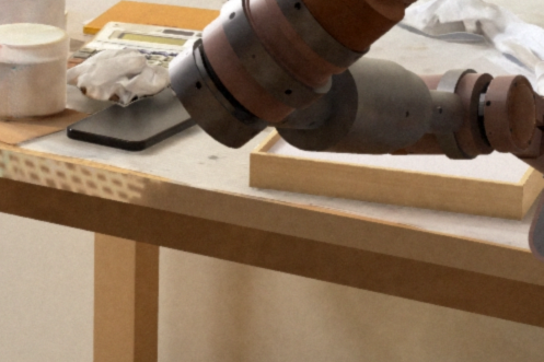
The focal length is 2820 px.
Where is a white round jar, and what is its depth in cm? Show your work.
Position in the image: (21, 96)
Edges: (24, 64), (24, 120)
Size in pixels = 120 - 64 = 56 px
Physical size ≈ 4.8 cm
Depth = focal length · physical size / size in pixels = 2820 · 4.8 / 56 = 241.7 cm
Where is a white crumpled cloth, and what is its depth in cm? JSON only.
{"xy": [507, 31], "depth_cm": 260.6}
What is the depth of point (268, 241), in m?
2.320
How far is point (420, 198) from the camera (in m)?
2.170
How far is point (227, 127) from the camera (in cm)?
155.1
